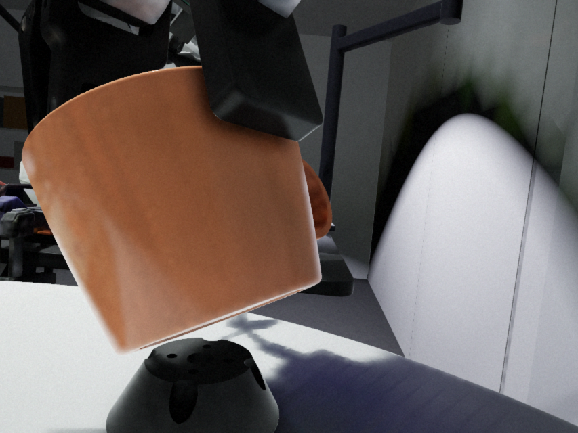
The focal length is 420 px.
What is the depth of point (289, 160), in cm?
8.5
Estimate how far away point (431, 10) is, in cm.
67.6
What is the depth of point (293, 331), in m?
0.30
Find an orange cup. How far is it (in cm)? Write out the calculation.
Position in the image: (218, 234)
Endpoints: (131, 75), (232, 317)
Apparent span = √((232 − 131)² + (317 − 75)²) = 262 px
Actual span ≈ 4.4 cm
Depth = focal length × actual span ÷ apparent span = 420 × 4.4 ÷ 262 = 7.1 cm
